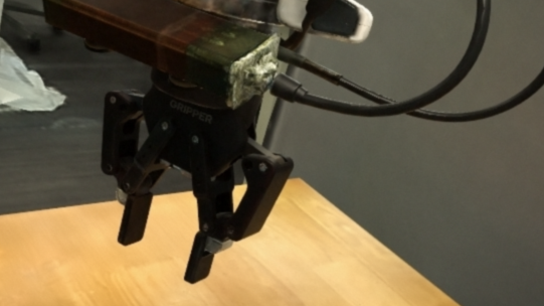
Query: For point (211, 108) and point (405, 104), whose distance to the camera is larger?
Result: point (211, 108)
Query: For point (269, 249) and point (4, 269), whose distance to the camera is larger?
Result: point (269, 249)
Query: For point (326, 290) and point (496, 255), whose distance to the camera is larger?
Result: point (496, 255)
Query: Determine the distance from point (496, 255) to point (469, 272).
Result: approximately 61 mm
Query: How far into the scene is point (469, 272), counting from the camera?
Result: approximately 1119 mm
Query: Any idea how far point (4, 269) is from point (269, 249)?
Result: approximately 333 mm
